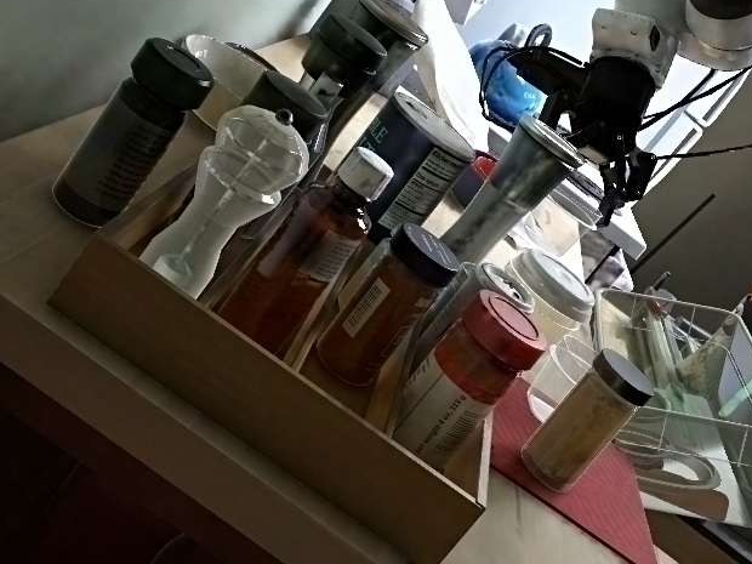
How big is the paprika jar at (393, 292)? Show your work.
Physical span ≈ 11.2 cm
Edge pixels: (331, 371), (437, 238)
Apparent span = √((437 - 331)² + (371 - 238)²) = 170 px
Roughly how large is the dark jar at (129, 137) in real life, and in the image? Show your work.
Physical span ≈ 12.8 cm
Edge pixels: (75, 219), (187, 51)
Apparent span = √((187 - 75)² + (219 - 51)²) = 202 px
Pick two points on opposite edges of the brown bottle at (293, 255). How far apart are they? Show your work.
Physical span ≈ 4.5 cm
Edge pixels: (270, 239), (330, 282)
Apparent span = √((330 - 270)² + (282 - 239)²) = 74 px
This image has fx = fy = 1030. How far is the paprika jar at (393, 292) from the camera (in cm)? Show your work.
Depth = focal length × physical span / apparent span = 1030 × 11.2 / 170 = 67.9 cm
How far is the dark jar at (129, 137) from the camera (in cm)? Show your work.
Depth = focal length × physical span / apparent span = 1030 × 12.8 / 202 = 65.3 cm
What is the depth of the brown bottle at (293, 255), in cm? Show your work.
Depth = focal length × physical span / apparent span = 1030 × 4.5 / 74 = 62.6 cm
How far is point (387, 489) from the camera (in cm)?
57.2
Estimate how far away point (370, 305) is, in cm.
67.4
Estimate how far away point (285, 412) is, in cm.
56.4
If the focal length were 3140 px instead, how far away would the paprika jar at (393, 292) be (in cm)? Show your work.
Depth = focal length × physical span / apparent span = 3140 × 11.2 / 170 = 206.9 cm
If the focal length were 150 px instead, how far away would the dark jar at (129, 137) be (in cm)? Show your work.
Depth = focal length × physical span / apparent span = 150 × 12.8 / 202 = 9.5 cm
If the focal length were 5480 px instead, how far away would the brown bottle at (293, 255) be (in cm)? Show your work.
Depth = focal length × physical span / apparent span = 5480 × 4.5 / 74 = 333.2 cm
